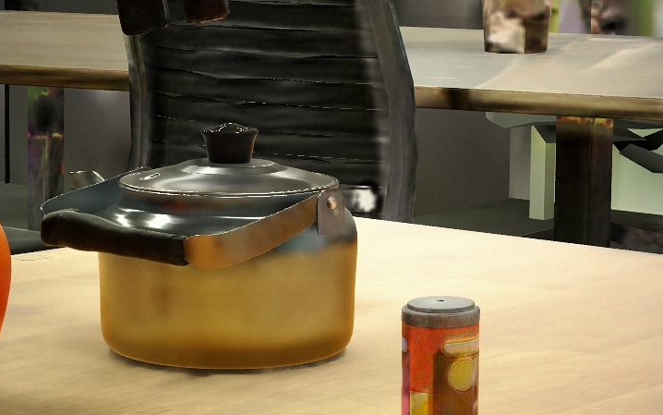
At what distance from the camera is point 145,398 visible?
92.3 cm

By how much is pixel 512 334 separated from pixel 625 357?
6.9 centimetres

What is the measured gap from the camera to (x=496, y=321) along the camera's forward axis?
3.622 feet

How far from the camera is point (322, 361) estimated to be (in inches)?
39.43

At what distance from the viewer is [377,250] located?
1.32 m

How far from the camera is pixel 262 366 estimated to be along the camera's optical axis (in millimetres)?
979

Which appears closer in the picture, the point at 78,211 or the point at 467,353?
the point at 467,353

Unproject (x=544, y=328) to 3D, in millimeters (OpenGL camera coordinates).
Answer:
(100, -57, -1086)

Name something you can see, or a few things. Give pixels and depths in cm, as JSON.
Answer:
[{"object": "silver kettle lid", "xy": [216, 174], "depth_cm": 99.2}, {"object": "small can", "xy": [451, 399], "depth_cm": 81.5}]

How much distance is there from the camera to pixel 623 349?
1.04 metres

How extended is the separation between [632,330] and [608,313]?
0.145ft

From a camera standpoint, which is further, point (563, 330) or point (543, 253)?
point (543, 253)

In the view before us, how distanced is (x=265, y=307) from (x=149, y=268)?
52 millimetres

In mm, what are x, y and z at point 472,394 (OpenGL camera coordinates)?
(50, -66, -820)

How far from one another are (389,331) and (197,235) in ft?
0.55

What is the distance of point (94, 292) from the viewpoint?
3.842 ft

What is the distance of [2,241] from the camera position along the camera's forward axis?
2.973ft
